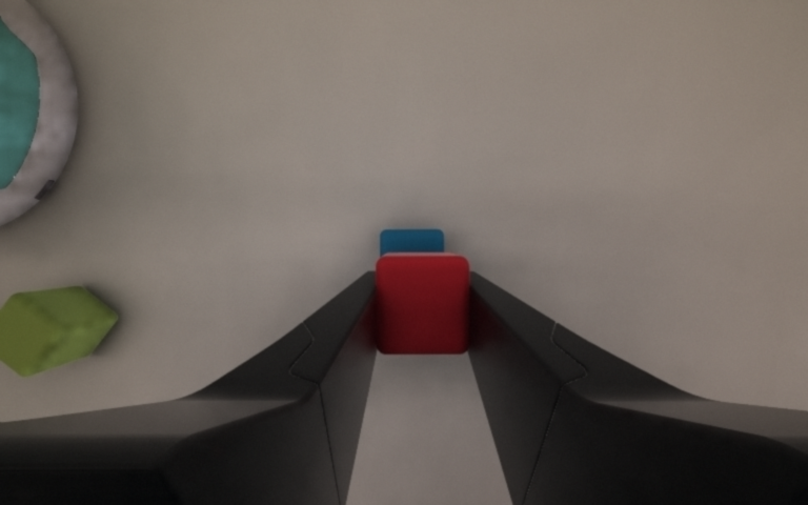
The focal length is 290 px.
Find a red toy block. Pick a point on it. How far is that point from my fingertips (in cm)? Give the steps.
Where the fingertips would meet: pixel (413, 287), depth ≈ 9.3 cm
Red toy block: pixel (413, 326), depth ≈ 7.6 cm
Forward = object depth − fingertip depth = 7.6 − 9.3 = -1.7 cm
Right of the fingertips ≈ 0.0 cm
Down from the fingertips ≈ 0.8 cm
Straight-line distance = √(forward² + right² + down²) = √((-1.7)² + 0.0² + 0.8²) = 1.9 cm
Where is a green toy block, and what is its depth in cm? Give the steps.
Location: (59, 330)
Edge pixels: (53, 288), (62, 364)
Size in the image = √((62 − 53)² + (364 − 288)²) = 77 px
Actual size ≈ 3.4 cm
Depth = focal length × actual size ÷ size in the image = 290 × 3.4 ÷ 77 = 12.8 cm
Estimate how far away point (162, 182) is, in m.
0.144
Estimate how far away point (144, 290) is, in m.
0.145
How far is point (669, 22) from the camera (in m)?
0.142
